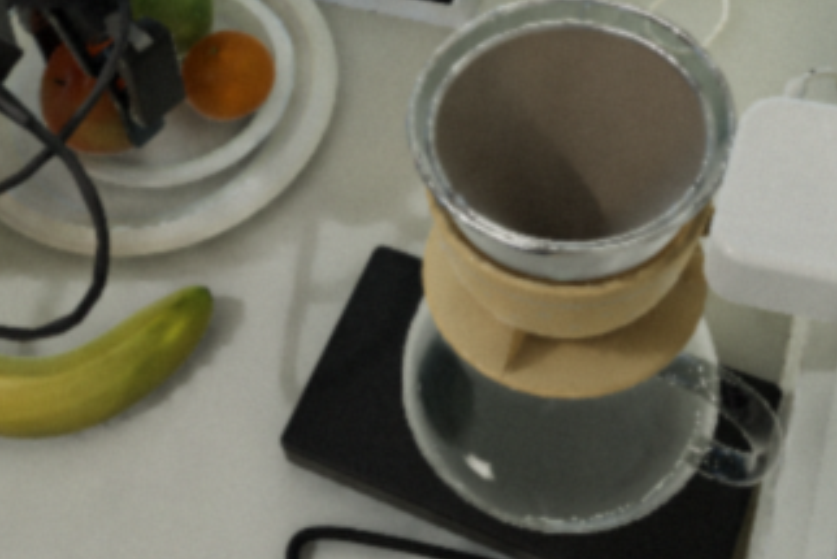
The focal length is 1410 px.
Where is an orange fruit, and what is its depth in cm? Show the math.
Pixel: (240, 81)
Opposite edges: (228, 29), (228, 118)
Size in pixels = 118 − 29 = 89 px
True size ≈ 5.0 cm
Depth = focal length × true size ÷ size in pixels = 1410 × 5.0 ÷ 89 = 79.2 cm
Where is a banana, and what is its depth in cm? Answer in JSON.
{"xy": [102, 378], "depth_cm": 68.8}
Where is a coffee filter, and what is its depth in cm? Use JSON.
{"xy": [638, 139], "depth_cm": 51.3}
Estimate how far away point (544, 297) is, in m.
0.480
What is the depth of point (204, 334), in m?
0.722
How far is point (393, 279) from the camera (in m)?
0.697
